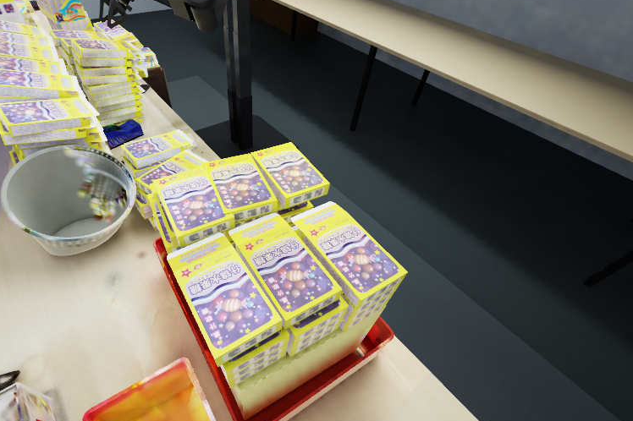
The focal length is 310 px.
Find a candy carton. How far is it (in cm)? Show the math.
Pixel: (229, 312)
Opposite edges: (191, 311), (254, 279)
Apparent size = sqrt((254 - 191)**2 + (311 - 279)**2) = 71 px
True size ~ 9.7 cm
Distance from the camera = focal length * true size / apparent size = 310 * 9.7 / 71 = 42.4 cm
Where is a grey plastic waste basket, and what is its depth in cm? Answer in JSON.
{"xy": [78, 190], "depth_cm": 87.8}
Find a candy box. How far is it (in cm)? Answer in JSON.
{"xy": [101, 52], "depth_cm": 105.6}
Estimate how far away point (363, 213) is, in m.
2.063
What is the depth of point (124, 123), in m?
1.232
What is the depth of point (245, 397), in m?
0.500
